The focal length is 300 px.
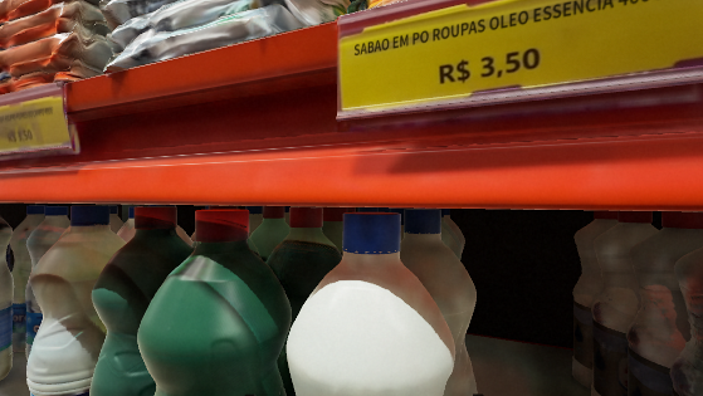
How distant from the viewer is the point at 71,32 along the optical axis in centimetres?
18.4

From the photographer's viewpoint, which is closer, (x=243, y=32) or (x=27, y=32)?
(x=243, y=32)

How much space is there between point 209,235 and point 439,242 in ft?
0.478

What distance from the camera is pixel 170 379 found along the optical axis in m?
0.134

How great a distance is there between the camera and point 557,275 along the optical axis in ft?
1.798

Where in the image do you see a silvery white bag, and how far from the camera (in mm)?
(307, 6), 144 mm

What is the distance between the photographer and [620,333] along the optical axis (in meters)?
0.339

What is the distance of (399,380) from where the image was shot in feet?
0.341

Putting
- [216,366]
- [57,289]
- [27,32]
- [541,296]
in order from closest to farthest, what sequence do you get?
[216,366]
[27,32]
[57,289]
[541,296]

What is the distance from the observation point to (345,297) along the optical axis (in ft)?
0.395

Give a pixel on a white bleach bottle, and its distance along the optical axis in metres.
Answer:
[355, 326], 0.112 metres

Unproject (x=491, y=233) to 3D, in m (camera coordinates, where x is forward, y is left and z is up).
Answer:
(0.592, -0.275, -0.070)

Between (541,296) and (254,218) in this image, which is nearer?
(254,218)

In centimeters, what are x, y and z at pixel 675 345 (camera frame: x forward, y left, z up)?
(26.2, -28.8, -13.1)

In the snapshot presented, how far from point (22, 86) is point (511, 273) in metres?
0.678

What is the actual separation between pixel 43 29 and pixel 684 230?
52.0 centimetres

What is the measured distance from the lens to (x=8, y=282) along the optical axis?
1.483 ft

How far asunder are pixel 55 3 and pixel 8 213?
1.670 meters

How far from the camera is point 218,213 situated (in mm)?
156
